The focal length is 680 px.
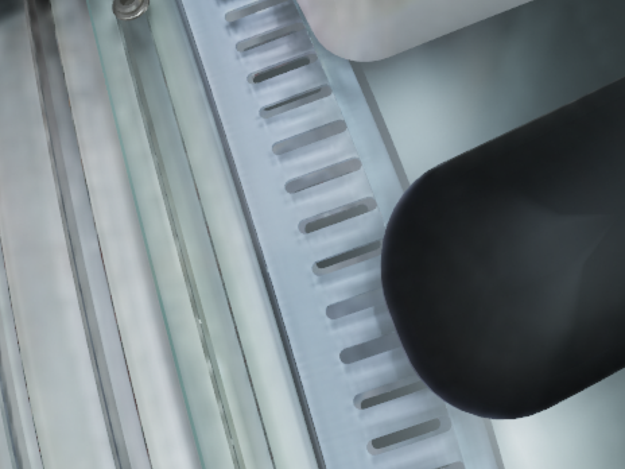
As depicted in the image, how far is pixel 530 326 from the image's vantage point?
127 millimetres

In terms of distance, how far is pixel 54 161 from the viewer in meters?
0.186

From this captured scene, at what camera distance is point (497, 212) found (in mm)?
133

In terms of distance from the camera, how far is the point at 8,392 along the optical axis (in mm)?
175

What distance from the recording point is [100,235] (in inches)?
6.95

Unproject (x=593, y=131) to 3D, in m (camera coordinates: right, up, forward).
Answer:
(0.061, 0.021, 0.137)

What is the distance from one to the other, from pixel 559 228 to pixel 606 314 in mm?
19

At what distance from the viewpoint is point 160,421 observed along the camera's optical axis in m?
0.161

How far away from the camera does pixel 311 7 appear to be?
0.525 feet

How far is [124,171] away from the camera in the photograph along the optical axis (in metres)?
0.181

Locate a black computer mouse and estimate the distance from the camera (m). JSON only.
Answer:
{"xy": [612, 213], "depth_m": 0.129}

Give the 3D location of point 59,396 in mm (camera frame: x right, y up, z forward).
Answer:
(-65, -43, 165)

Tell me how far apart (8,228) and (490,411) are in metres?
0.138

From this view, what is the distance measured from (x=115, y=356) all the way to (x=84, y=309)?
1.6 cm
